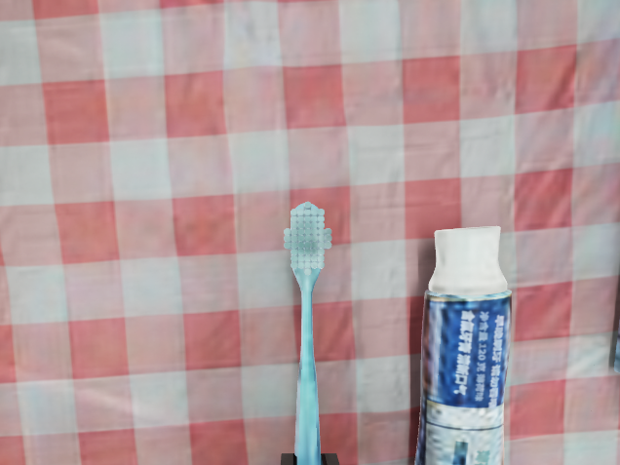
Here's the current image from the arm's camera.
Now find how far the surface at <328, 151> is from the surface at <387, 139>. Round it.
approximately 3 cm

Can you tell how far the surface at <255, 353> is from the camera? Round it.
approximately 17 cm

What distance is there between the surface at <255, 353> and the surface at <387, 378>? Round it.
approximately 7 cm

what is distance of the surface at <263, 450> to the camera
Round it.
approximately 16 cm

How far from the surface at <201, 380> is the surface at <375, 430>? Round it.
approximately 10 cm

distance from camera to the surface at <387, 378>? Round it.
approximately 17 cm

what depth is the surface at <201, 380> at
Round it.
approximately 17 cm

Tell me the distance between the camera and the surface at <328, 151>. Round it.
approximately 18 cm

